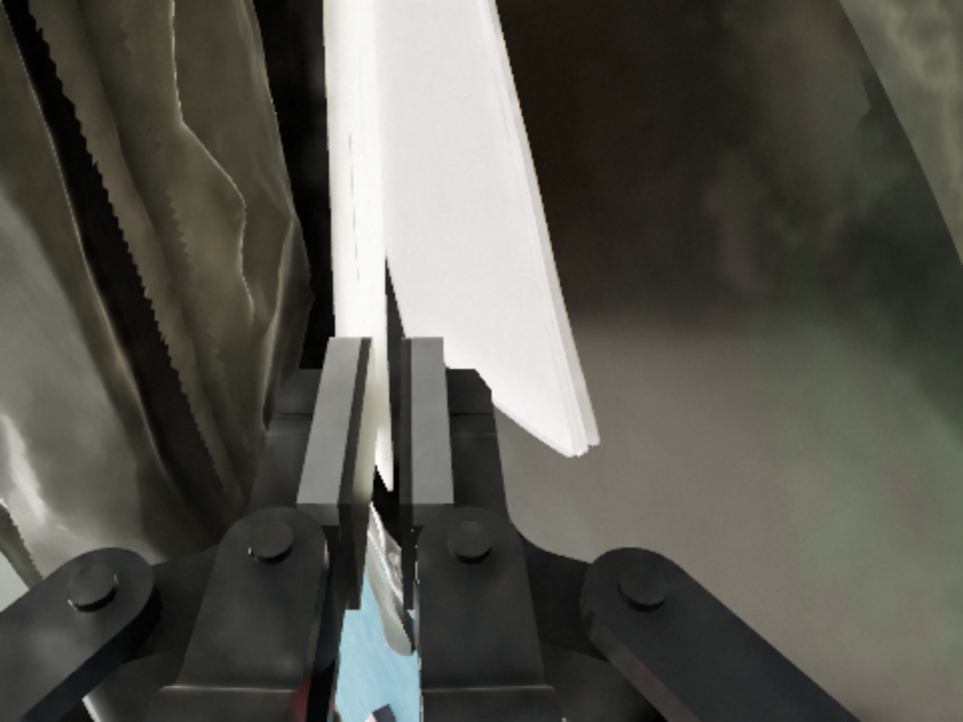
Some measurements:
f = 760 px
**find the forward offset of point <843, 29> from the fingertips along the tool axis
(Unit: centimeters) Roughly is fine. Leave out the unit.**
3

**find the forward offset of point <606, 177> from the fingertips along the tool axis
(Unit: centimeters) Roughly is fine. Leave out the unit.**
8

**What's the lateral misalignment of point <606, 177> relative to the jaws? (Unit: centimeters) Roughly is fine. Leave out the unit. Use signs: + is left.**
-5

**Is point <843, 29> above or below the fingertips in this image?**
above

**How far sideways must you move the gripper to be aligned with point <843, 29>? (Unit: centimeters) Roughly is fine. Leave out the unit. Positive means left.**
-7

